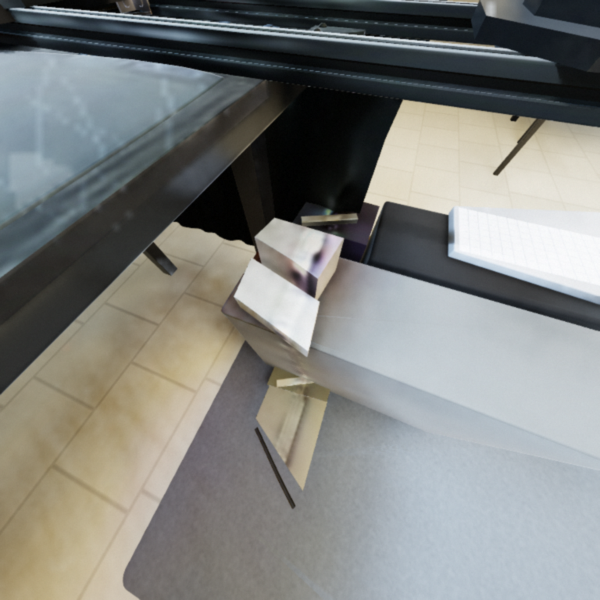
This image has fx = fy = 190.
Q: how far is it the white box at (x=286, y=308) to the point at (x=414, y=326)
A: 21.4cm
Q: how far is it the point at (x=295, y=566) to the point at (x=298, y=450)
A: 25.3cm
Q: how far is it the point at (x=594, y=22) to the point at (x=586, y=528)
A: 114.8cm
Q: how far is it the point at (x=209, y=594) to the point at (x=211, y=443)
A: 32.6cm
Q: Looking at this photo, is the point at (x=586, y=528) farther from the camera than the white box at (x=286, y=308)?
A: yes
Q: Which is closer to the camera if you compare the point at (x=414, y=326) and the point at (x=295, y=566)?
A: the point at (x=414, y=326)
